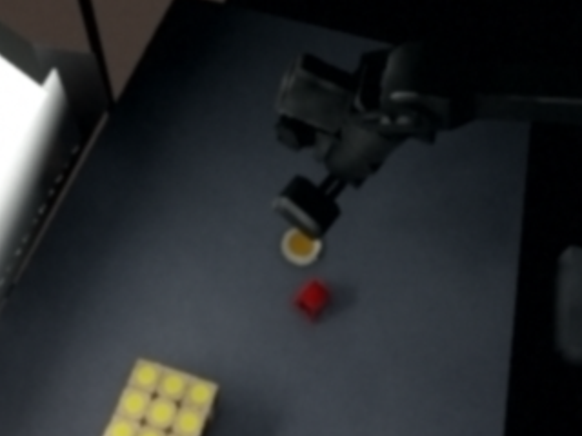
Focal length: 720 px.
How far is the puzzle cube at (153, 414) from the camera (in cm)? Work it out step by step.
Real size ≈ 9.0 cm
Edges: (120, 402), (205, 434)
Apparent size = √((205 - 120)² + (434 - 402)²) = 91 px
Distance from the camera = focal length × real size / apparent size = 720 × 9.0 / 91 = 71.2 cm
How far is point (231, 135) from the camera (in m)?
0.975
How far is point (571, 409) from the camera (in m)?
1.157
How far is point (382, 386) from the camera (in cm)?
84.4
